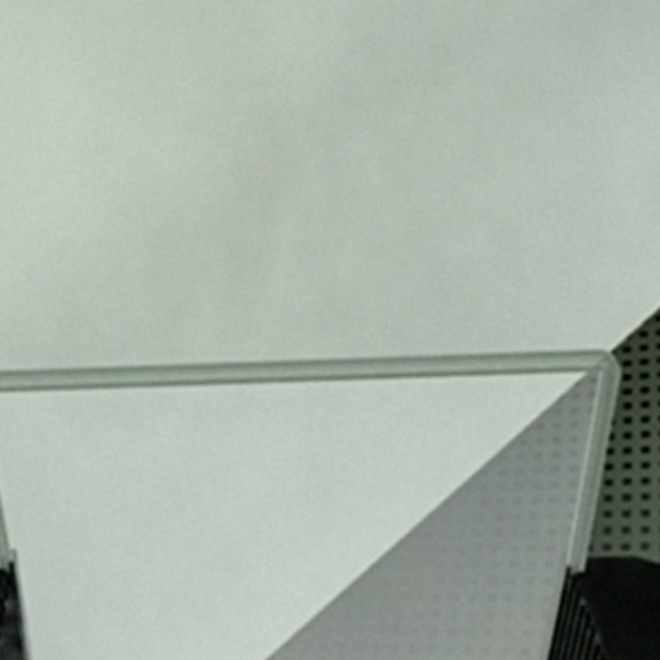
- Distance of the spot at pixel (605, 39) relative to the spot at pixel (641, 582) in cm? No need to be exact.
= 15
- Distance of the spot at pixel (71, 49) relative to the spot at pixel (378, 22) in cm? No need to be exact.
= 5
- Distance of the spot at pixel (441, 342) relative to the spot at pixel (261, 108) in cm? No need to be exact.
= 6
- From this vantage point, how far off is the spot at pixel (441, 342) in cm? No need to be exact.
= 23
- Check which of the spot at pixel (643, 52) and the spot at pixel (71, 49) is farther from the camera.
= spot at pixel (643, 52)
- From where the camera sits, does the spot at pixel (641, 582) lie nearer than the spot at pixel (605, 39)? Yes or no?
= yes
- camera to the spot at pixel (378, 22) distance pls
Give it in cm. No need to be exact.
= 20
